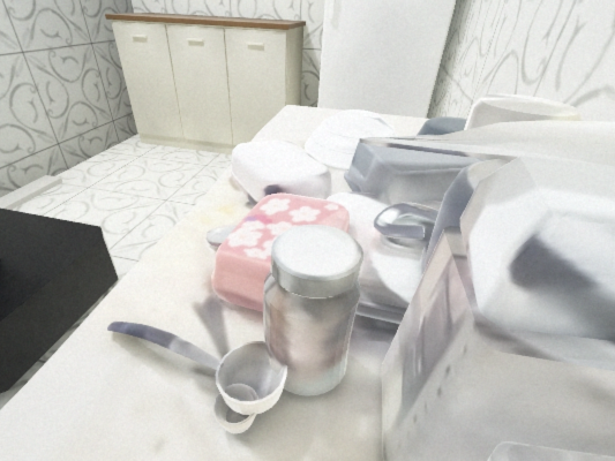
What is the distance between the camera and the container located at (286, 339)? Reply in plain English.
The container located at (286, 339) sits about 23.7 cm away.

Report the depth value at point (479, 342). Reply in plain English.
About 14.0 cm from the camera.

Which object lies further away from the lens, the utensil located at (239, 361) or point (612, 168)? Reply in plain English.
It would be the utensil located at (239, 361).

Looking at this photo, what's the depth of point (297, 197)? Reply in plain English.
That's 44.7 cm.

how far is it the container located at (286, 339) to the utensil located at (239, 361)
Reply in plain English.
~6.1 cm

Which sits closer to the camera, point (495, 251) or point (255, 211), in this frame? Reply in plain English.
Point (495, 251).

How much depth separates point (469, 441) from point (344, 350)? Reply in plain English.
I'd say 8.7 cm.

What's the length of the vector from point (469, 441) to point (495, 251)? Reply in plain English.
About 10.4 cm, straight-line.

